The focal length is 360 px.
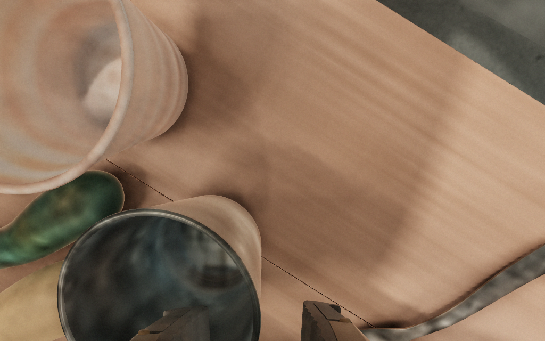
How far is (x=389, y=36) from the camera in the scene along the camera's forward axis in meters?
0.19

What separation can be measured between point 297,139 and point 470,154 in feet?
0.30

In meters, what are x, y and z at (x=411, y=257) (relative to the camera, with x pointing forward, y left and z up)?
(0.202, -0.077, -0.048)

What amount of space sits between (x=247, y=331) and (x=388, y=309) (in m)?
0.10

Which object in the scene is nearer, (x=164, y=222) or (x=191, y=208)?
(x=191, y=208)

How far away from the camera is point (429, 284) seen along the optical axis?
0.667 ft

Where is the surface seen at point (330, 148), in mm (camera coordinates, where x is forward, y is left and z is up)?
(198, -32, 12)

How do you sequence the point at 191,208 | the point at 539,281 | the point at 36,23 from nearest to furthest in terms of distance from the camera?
the point at 191,208, the point at 36,23, the point at 539,281

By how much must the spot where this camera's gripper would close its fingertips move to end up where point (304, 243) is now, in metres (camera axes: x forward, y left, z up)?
(0.062, -0.026, 0.010)

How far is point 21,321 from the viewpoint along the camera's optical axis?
19.2cm

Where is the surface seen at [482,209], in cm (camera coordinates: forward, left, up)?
(19.4, -11.2, -2.1)

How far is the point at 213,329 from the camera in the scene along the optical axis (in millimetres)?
177

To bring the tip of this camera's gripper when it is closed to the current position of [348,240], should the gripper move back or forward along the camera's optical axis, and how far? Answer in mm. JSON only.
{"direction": "forward", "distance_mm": 59}

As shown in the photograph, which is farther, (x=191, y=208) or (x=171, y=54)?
(x=171, y=54)

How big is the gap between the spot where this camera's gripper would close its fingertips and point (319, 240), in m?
0.07

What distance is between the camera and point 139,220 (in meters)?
0.17

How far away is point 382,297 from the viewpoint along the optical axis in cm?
20.8

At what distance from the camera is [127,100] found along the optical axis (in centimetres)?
11.5

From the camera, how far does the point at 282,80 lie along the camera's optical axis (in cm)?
19.6

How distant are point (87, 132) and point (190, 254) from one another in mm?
89

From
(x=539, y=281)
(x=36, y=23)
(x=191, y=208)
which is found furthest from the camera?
(x=539, y=281)

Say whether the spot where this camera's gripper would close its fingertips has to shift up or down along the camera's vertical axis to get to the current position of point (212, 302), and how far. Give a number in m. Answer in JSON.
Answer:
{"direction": "down", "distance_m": 0.020}

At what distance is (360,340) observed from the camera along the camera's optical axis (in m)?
0.09

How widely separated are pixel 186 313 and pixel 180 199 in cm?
9.8

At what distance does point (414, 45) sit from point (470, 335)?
16.3cm

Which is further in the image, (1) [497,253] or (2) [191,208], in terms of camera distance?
(1) [497,253]

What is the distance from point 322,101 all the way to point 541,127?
111 millimetres
